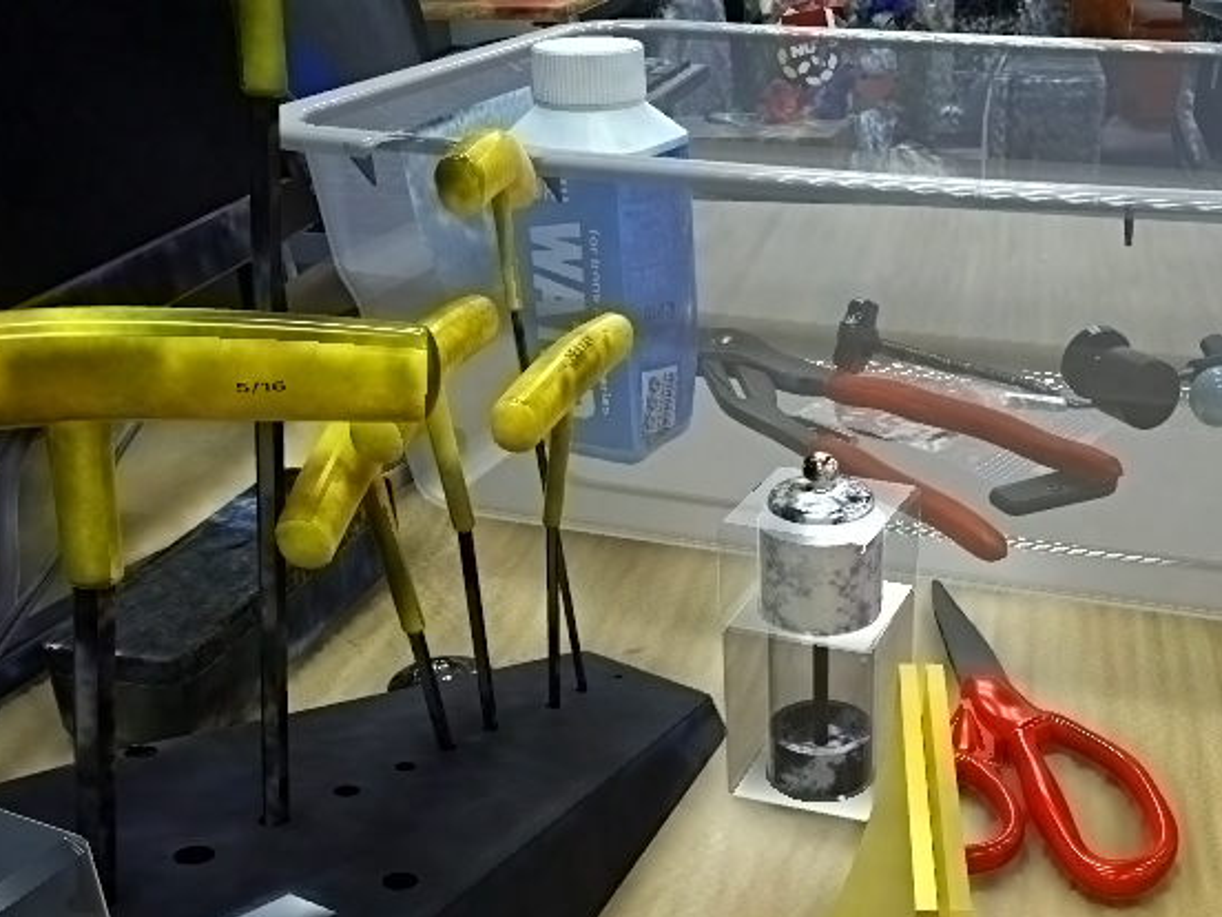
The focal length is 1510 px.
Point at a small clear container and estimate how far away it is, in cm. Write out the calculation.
Location: (789, 694)
Opposite edges: (808, 810), (821, 452)
Size in the image = √((821 − 808)² + (810 − 452)²) = 358 px
Physical size ≈ 9.2 cm
Distance from the camera = focal length × physical size ÷ size in the image = 1510 × 9.2 ÷ 358 = 38.8 cm
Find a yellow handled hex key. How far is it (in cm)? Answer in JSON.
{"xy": [370, 366], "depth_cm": 25.7}
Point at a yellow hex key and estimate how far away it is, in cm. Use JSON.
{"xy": [302, 537], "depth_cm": 29.1}
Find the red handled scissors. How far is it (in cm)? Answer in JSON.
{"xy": [997, 709], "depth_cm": 41.4}
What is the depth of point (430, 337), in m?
0.262
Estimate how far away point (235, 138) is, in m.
0.590
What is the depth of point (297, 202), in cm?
62.2
